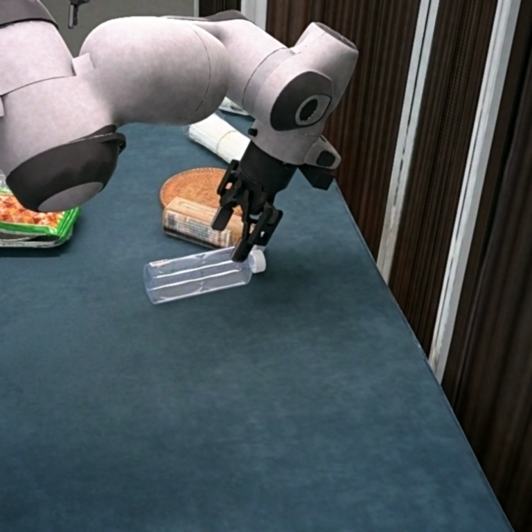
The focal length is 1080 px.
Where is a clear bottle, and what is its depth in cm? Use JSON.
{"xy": [192, 270], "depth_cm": 152.5}
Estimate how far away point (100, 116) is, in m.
1.030
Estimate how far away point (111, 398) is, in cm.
139.0
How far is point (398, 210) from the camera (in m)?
1.928
